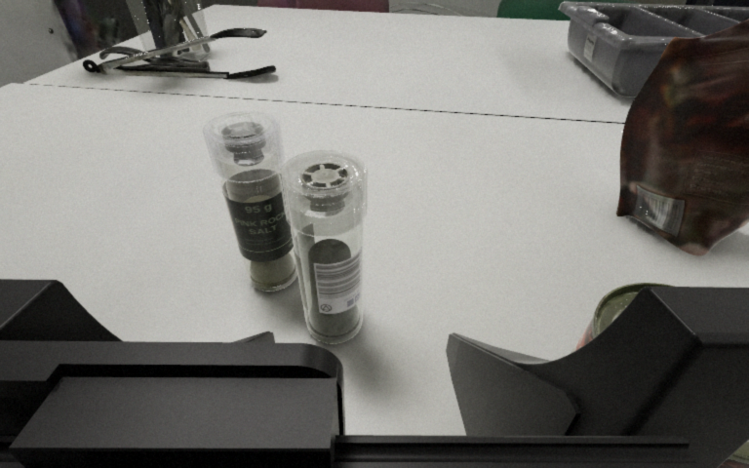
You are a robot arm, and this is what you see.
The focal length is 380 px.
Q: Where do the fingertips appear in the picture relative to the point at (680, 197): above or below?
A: Below
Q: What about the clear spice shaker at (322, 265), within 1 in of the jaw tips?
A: No
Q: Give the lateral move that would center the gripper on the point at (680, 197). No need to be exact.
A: Right 11 in
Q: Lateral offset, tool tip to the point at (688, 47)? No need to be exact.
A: Right 9 in
